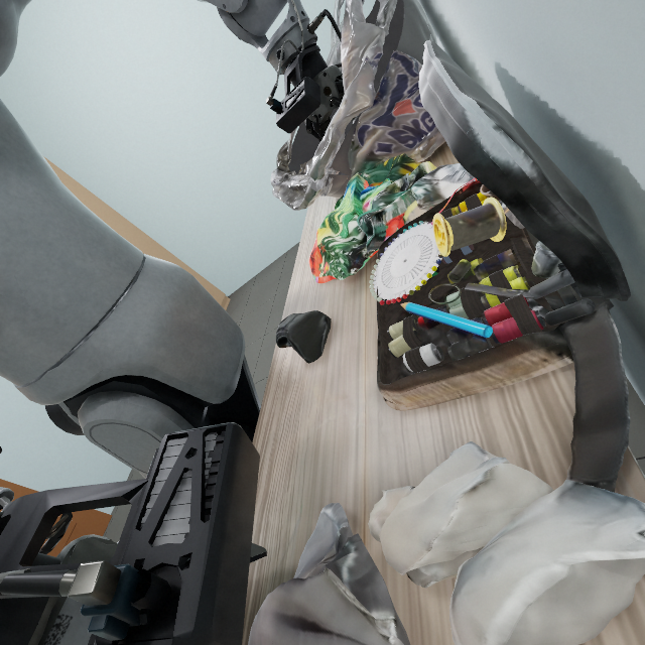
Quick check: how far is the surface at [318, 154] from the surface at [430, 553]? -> approx. 46 cm
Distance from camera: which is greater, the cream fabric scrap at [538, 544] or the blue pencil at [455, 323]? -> the blue pencil
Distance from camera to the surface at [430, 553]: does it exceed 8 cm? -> yes
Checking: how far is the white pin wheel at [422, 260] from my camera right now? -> approx. 30 cm
